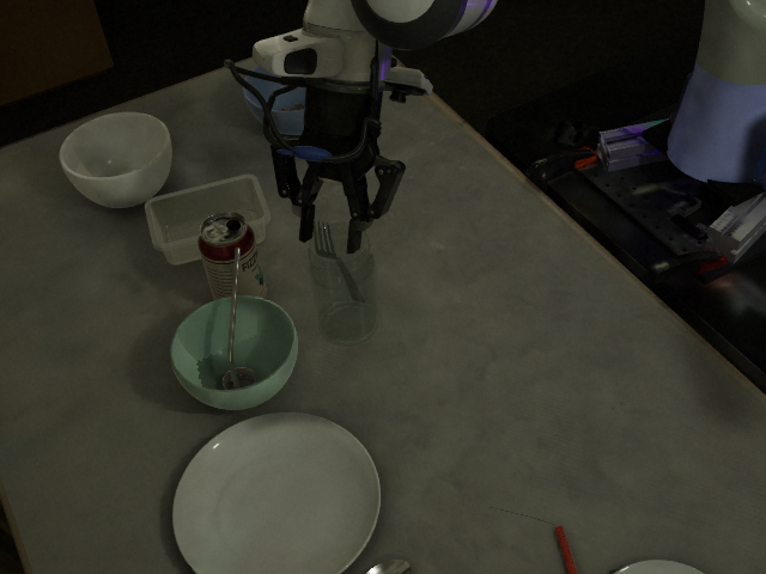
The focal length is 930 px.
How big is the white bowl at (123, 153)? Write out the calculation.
True size ≈ 14.4 cm
Edges: (59, 160), (171, 160)
Size in pixels = 171 - 59 = 112 px
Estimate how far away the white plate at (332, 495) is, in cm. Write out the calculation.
True size ≈ 20.8 cm
Edges: (174, 493), (380, 493)
Size in pixels = 380 - 174 = 206 px
Distance = focal length · true size / size in pixels = 930 · 20.8 / 206 = 93.9 cm
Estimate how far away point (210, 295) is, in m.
1.15
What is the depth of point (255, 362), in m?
1.07
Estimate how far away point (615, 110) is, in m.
1.39
